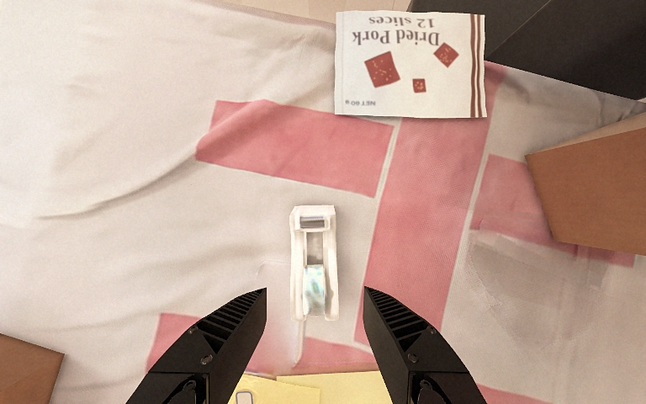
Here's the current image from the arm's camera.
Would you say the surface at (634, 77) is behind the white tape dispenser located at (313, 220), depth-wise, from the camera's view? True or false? true
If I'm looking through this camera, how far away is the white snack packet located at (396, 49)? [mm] 213 mm
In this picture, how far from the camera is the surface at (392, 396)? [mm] 83 mm
